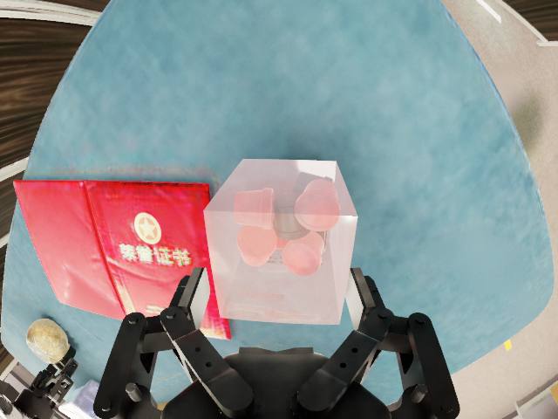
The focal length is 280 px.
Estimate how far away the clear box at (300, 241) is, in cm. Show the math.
Physical size ≈ 8.2 cm
Endpoints: (206, 238), (353, 243)
Apparent size = √((353 − 206)² + (243 − 238)²) = 147 px
Distance from the camera = focal length × physical size ÷ apparent size = 280 × 8.2 ÷ 147 = 15.6 cm
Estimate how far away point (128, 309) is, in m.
0.34
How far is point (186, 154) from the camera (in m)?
0.25
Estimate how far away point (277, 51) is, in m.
0.21
